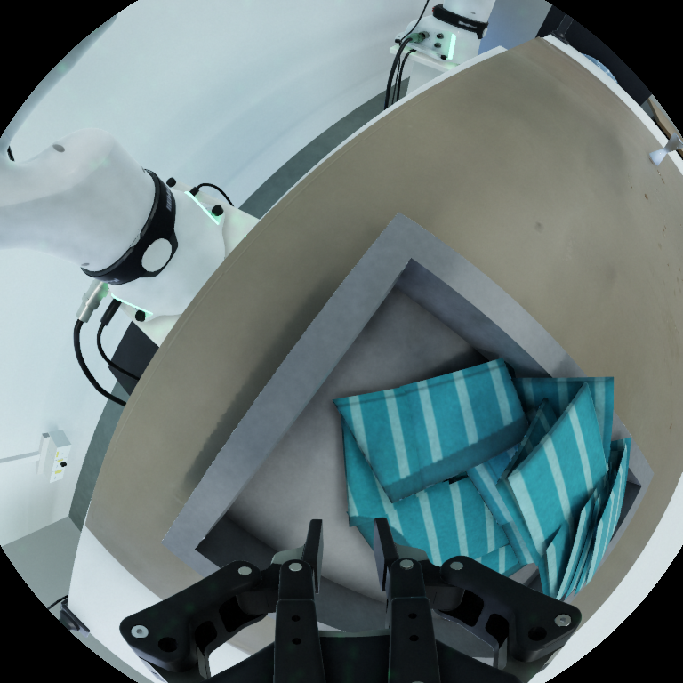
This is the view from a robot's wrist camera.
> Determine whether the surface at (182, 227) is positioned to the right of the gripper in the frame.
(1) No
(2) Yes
1
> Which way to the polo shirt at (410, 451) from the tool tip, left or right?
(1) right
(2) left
1
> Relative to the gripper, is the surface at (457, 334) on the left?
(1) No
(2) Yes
1
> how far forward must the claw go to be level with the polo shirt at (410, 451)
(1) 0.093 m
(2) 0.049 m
2
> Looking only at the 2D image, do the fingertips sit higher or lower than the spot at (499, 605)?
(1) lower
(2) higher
2
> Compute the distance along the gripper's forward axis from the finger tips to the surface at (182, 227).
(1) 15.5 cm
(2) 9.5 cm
2
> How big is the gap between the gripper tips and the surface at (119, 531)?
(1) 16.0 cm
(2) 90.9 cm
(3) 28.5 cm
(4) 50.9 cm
3
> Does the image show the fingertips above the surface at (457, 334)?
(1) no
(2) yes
1
